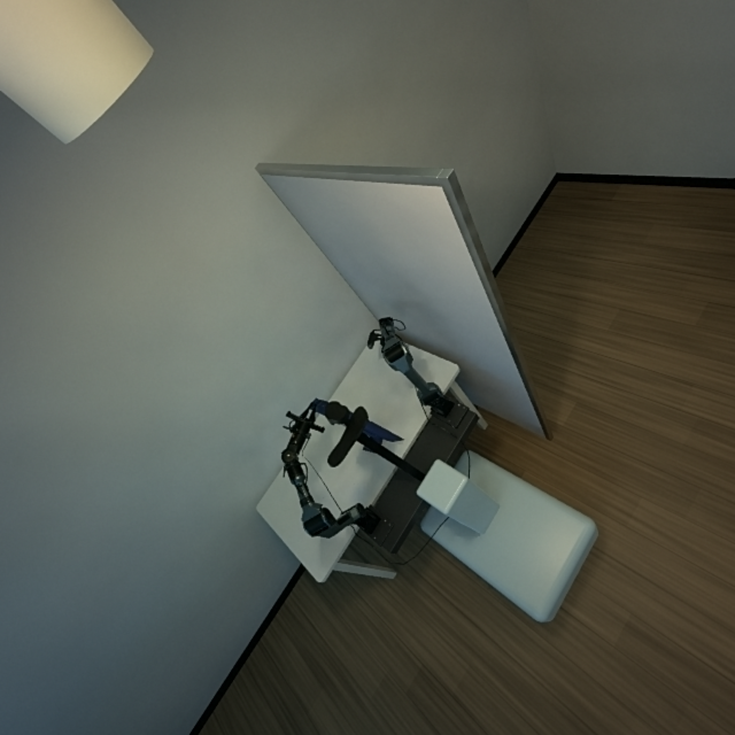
> Work out how far pixel <262, 107> is from the camera's viewpoint. Measure in meters.
1.50
> If I drew a straight line from pixel <262, 107> to pixel <62, 325>, how long would it be? Measure in meters.
1.05
> I'd like the distance from the camera to pixel <487, 291>. Measure in meters.
1.29
> Pixel <95, 440> is how far from the camera? Measure in meters.
1.51
> Range to pixel <345, 708>? Measure in meters.
2.20
> Camera distance of pixel <363, 383>? Measure in meters.
2.21
> Give the depth of pixel <253, 300> relative to the camera. Measure in meters.
1.75
